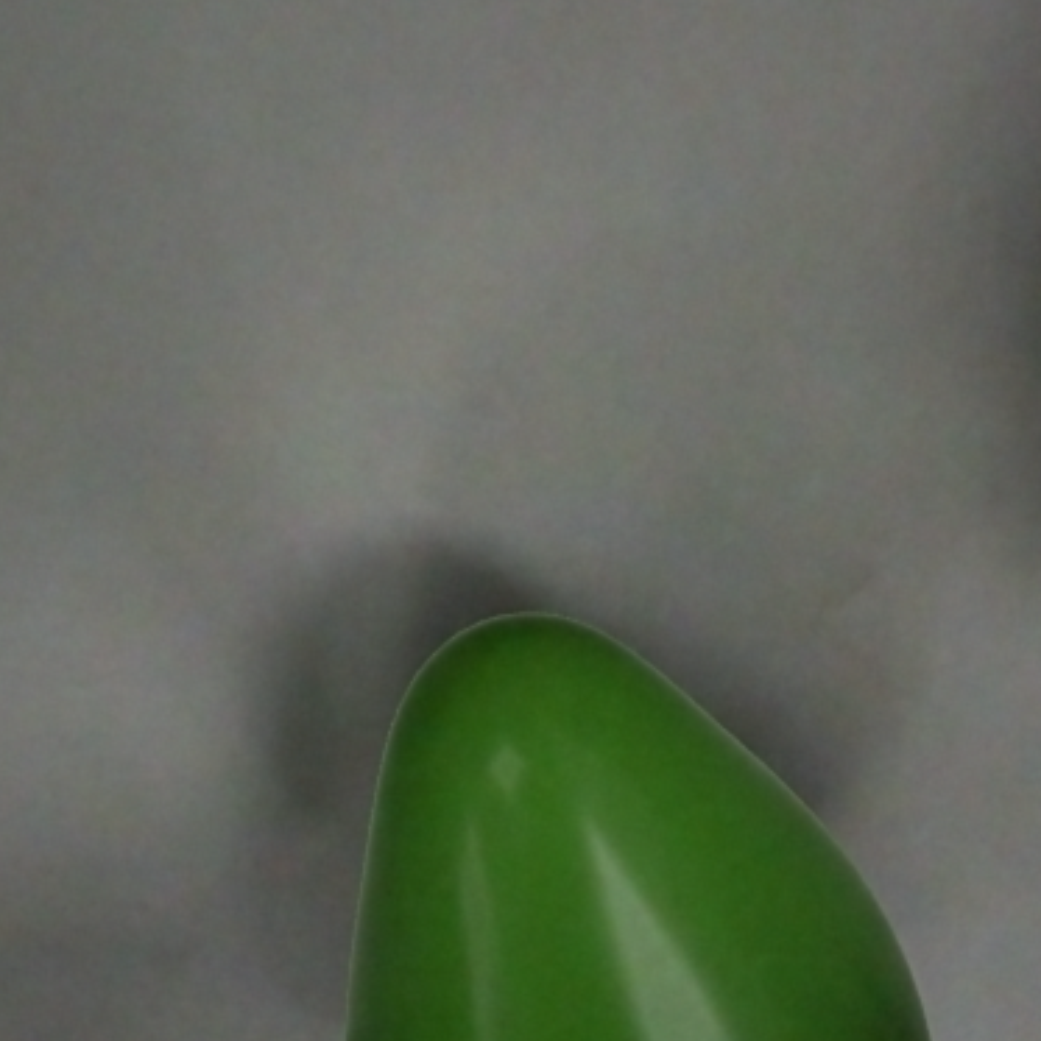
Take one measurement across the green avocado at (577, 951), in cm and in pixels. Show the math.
True size ≈ 4.9 cm
Edges: (352, 951), (900, 951)
Size in the image = 900 - 352 = 548 px
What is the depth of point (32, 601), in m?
0.10
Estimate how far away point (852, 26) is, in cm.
8.9
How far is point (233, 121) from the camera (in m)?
0.08
